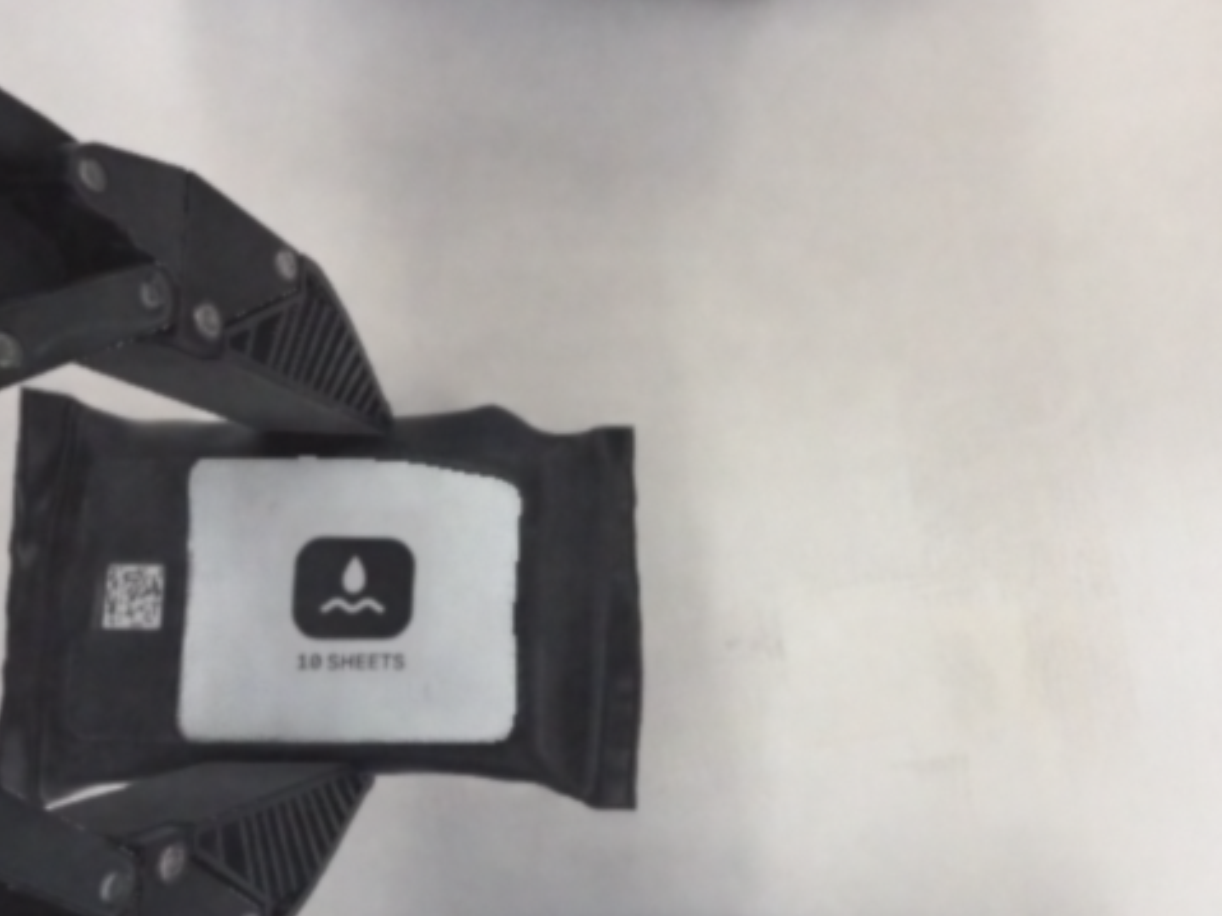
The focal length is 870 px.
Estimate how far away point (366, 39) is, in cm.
25.5
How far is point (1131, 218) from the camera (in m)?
0.27
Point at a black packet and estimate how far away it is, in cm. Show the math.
Location: (246, 557)
Edges: (5, 596), (642, 616)
Size in the image = √((642 - 5)² + (616 - 596)²) = 637 px
Physical size ≈ 12.9 cm
Depth = focal length · physical size / size in the image = 870 · 12.9 / 637 = 17.6 cm
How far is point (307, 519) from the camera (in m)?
0.17
